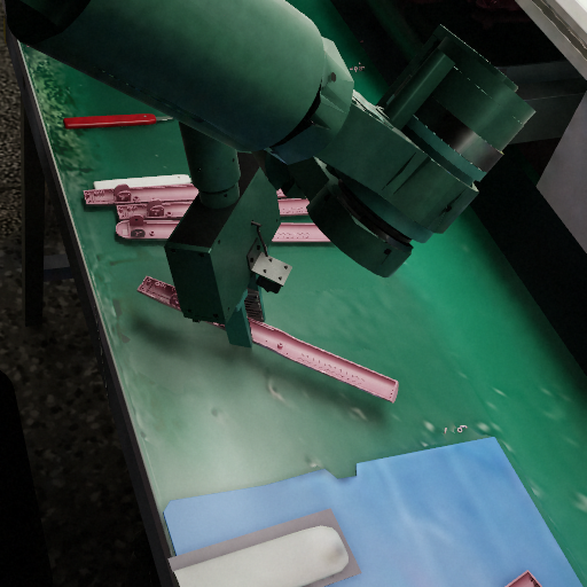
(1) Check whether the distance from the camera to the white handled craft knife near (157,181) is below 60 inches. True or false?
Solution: True
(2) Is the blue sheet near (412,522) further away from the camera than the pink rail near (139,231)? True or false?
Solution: False
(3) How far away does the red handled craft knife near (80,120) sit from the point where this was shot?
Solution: 43.8 inches, roughly.
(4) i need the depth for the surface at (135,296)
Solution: Roughly 37.5 inches.
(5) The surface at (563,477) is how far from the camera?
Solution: Somewhere near 36.1 inches.
